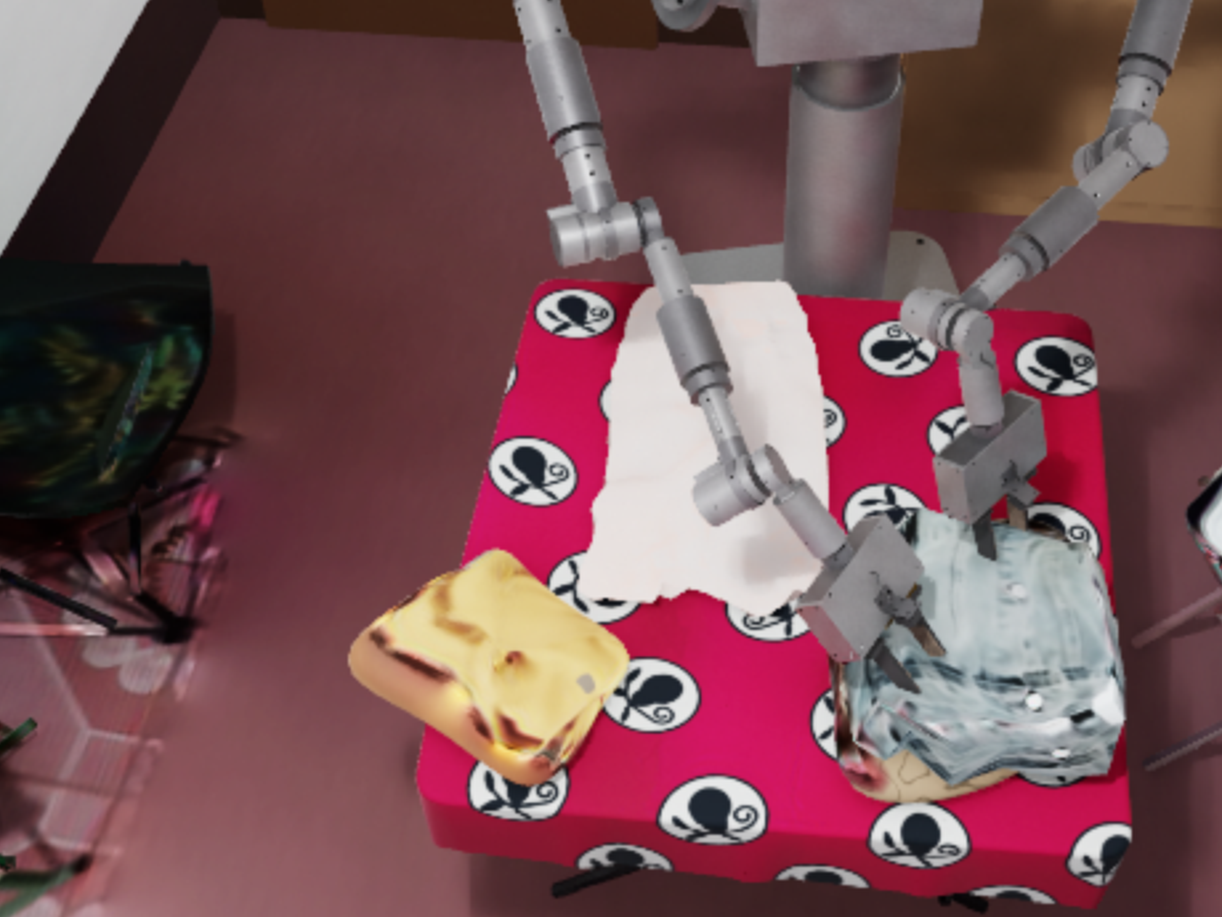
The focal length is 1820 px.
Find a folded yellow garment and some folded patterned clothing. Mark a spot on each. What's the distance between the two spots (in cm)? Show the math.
Folded yellow garment: at (479, 644), depth ≈ 214.2 cm
Folded patterned clothing: at (891, 782), depth ≈ 205.4 cm
Gap across the image ≈ 49.7 cm
Depth gap = 214.2 - 205.4 = 8.8 cm
Straight-line distance = √(gap across the image² + depth gap²) = √(49.7² + 8.8²) = 50.5 cm
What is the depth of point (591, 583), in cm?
225.0
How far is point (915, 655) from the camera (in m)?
2.093
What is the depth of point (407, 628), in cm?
214.6
